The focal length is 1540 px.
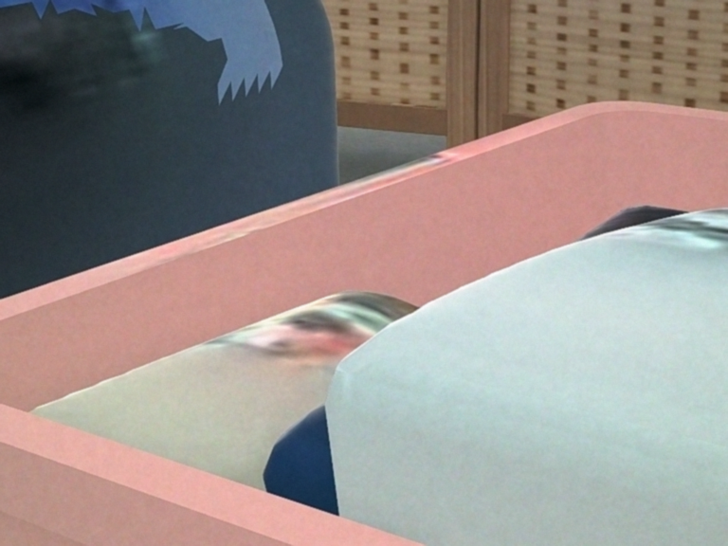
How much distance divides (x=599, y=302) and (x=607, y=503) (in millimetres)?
42

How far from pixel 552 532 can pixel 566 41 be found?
1.46 m

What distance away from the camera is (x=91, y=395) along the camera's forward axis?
0.34 meters

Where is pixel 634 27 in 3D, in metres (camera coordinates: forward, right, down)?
(1.600, 0.281, -0.255)

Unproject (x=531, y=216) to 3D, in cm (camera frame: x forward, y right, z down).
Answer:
(50.5, 5.5, -1.8)

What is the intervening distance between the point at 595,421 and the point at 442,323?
0.04 m

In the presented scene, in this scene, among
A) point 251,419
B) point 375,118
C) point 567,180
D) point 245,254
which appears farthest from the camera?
point 375,118

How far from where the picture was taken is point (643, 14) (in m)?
1.59

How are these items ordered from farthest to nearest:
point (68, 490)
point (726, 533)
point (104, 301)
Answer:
point (104, 301), point (68, 490), point (726, 533)

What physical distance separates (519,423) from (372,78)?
1579 millimetres

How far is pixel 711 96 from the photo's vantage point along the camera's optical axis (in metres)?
1.56

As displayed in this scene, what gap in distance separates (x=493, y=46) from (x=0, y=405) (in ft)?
4.76

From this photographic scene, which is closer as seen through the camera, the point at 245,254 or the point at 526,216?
the point at 245,254

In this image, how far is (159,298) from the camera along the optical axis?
384 mm

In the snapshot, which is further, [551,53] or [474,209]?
[551,53]

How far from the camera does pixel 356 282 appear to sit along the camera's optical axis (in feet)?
1.45

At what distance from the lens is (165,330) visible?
0.39 m

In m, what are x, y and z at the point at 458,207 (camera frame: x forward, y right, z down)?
(0.473, 0.029, -0.020)

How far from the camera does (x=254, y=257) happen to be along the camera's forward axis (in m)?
0.41

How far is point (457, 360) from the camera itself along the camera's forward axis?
24.8cm

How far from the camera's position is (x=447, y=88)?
5.729 feet

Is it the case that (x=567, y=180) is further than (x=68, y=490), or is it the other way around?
(x=567, y=180)
